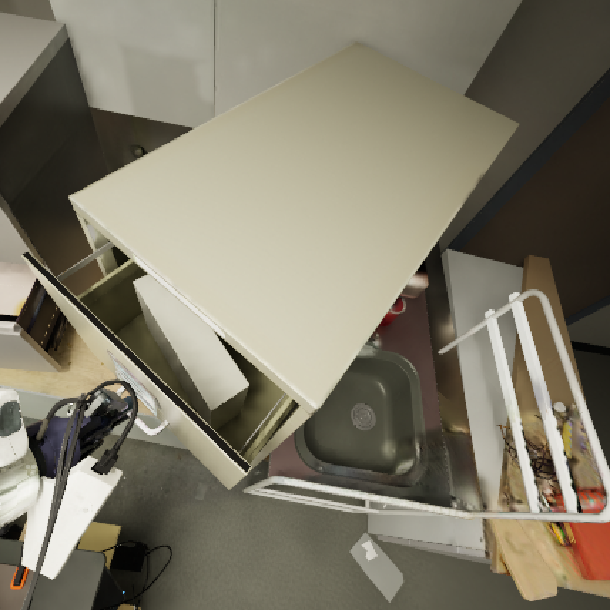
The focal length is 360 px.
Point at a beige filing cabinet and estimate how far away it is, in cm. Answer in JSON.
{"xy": [358, 163], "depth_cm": 55.2}
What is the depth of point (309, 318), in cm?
39.1
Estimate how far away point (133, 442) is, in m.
1.76
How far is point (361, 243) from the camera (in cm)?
46.3
